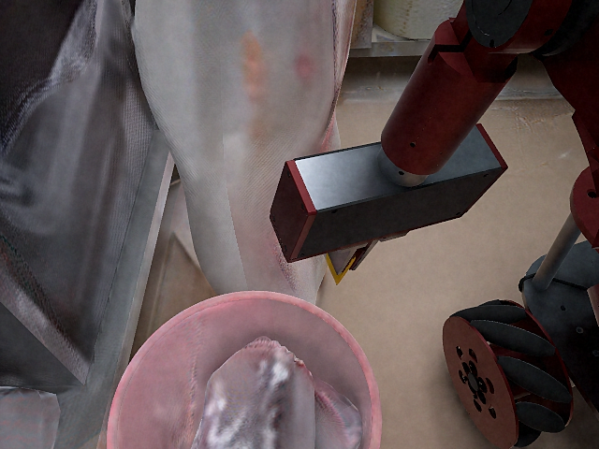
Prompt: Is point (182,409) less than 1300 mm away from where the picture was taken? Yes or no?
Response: yes

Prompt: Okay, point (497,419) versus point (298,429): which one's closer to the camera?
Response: point (298,429)

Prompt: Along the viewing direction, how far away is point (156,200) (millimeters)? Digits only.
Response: 827

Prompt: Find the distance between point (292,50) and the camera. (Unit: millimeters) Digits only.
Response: 522

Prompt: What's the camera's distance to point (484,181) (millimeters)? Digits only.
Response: 394

